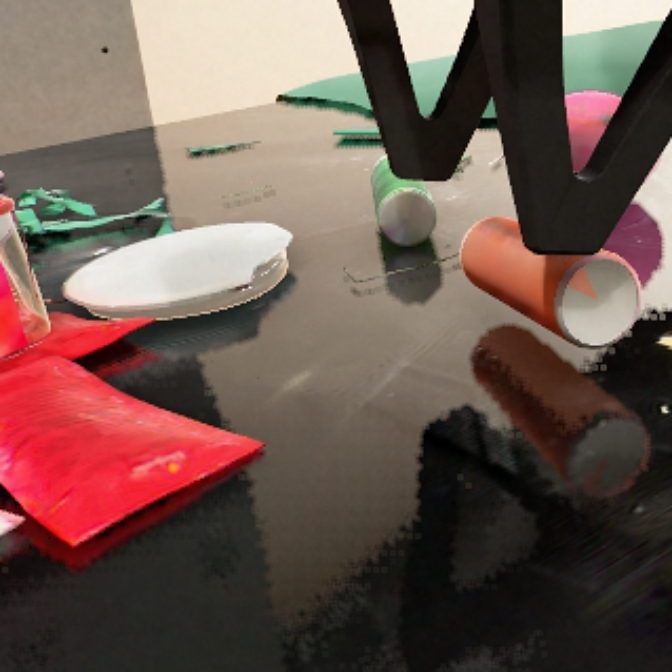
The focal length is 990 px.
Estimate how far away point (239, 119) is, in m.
0.552
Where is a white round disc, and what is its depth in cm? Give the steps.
Position in the image: (220, 260)
Edges: (63, 293), (286, 256)
Apparent span = √((286 − 63)² + (293 − 256)²) = 226 px
Physical span ≈ 5.8 cm
Distance = focal length × physical span ÷ apparent span = 990 × 5.8 ÷ 226 = 25.4 cm
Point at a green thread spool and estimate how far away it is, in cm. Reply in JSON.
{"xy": [407, 228], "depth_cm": 28.8}
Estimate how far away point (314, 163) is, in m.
0.419
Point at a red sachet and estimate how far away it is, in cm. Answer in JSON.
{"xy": [85, 462], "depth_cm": 17.1}
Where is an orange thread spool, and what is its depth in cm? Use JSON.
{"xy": [517, 277], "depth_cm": 20.2}
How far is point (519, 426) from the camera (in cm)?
18.1
